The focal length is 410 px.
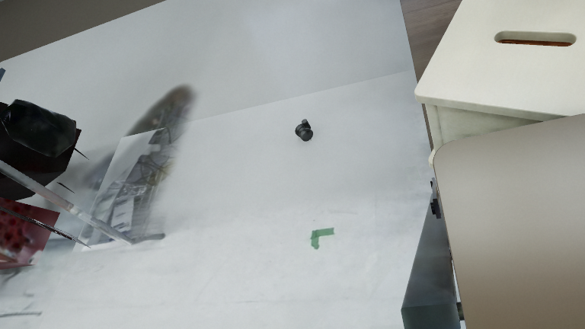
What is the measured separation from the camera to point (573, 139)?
259 mm

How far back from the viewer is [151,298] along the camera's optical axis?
1.386 metres

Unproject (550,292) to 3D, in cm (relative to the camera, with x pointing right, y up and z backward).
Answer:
(13.6, -6.7, -21.7)

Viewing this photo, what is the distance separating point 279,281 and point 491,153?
103.9 centimetres

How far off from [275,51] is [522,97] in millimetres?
1725

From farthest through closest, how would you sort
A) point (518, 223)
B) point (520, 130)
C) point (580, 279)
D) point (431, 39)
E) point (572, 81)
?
point (431, 39) → point (572, 81) → point (520, 130) → point (518, 223) → point (580, 279)

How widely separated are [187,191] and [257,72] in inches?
25.57

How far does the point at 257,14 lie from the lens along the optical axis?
221.6cm

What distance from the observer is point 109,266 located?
155.3cm

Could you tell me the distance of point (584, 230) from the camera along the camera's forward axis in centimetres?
22.7

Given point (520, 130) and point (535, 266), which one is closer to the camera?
point (535, 266)

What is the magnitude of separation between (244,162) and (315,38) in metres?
0.698

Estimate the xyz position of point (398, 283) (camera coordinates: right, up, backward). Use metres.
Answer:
(0.281, -0.316, -1.094)

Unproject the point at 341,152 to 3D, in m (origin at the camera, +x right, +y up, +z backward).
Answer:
(0.170, 0.041, -1.430)

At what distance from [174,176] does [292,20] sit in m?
0.968

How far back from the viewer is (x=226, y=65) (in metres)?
2.044

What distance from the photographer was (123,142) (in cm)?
201.0

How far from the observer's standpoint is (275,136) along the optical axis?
1.608 meters

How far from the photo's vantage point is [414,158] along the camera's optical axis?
1299 mm

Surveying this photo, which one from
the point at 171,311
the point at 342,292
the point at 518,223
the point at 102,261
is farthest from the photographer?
the point at 102,261

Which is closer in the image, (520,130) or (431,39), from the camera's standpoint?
(520,130)

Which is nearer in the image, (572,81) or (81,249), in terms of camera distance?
(572,81)

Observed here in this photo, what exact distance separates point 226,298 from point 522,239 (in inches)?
45.29
